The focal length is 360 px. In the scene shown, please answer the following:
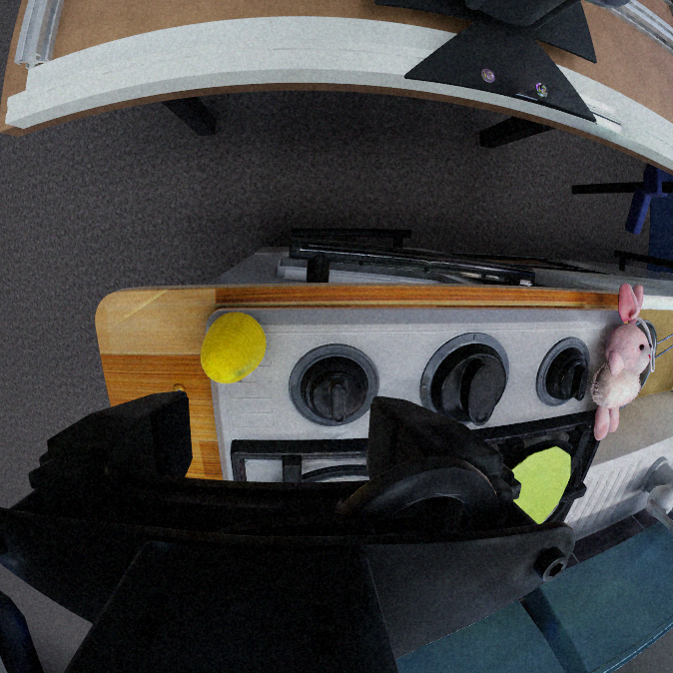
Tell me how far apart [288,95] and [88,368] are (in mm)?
772

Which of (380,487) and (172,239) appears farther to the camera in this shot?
(172,239)

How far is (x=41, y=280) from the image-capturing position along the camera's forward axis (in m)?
0.64

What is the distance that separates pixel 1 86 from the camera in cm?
45.4

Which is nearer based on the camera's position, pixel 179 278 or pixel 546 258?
pixel 179 278

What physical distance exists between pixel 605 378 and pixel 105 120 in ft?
2.98

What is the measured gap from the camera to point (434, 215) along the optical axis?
70.2cm

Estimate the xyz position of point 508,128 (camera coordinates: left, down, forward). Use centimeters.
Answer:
(-33.8, -38.4, 54.5)

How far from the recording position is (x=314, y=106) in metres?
0.61

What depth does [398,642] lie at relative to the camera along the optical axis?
0.138 ft

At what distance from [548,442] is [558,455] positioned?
0.50 inches

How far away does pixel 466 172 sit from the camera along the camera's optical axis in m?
0.68

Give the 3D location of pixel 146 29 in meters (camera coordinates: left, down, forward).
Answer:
(0.107, -0.183, 0.133)

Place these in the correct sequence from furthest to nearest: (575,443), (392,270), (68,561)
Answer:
(392,270) > (575,443) > (68,561)

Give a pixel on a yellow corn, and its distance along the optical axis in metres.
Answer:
(228, 352), 0.145 metres

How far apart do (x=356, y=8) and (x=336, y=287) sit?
17.0 cm

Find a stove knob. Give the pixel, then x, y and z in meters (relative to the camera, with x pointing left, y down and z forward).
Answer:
[454, 393], at (-0.066, 0.032, 0.191)

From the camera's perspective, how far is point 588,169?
27.62 inches

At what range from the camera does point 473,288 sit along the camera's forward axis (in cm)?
19.8

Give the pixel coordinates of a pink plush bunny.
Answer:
(614, 379)
